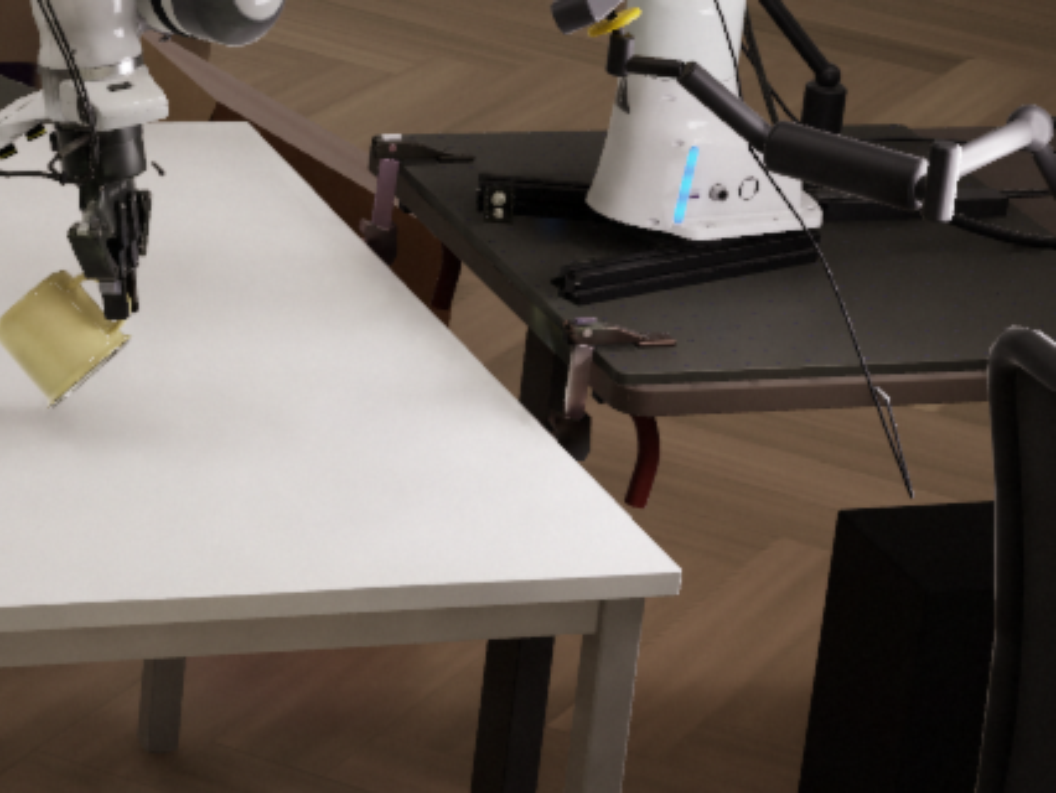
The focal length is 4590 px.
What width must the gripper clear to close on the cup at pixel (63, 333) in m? Approximately 0.09 metres.
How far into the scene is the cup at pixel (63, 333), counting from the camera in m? Approximately 3.93 metres.
